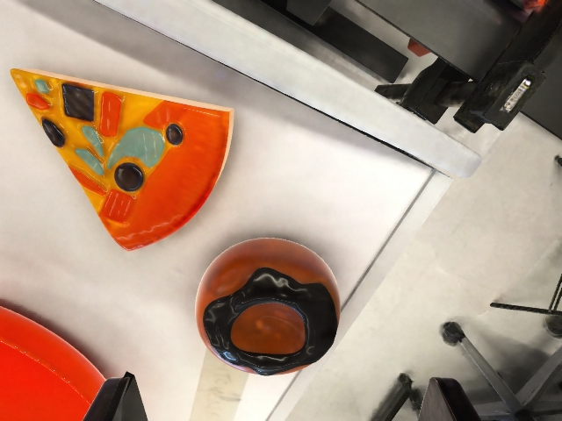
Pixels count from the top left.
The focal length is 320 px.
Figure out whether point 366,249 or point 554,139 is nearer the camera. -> point 366,249
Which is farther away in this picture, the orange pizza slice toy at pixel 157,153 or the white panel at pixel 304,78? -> orange pizza slice toy
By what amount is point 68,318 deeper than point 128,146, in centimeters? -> 4.7
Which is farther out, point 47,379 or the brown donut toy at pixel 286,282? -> point 47,379
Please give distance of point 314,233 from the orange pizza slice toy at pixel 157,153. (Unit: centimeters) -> 6.9
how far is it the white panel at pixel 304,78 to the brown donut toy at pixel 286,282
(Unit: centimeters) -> 7.2
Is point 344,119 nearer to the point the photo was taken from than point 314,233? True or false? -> True
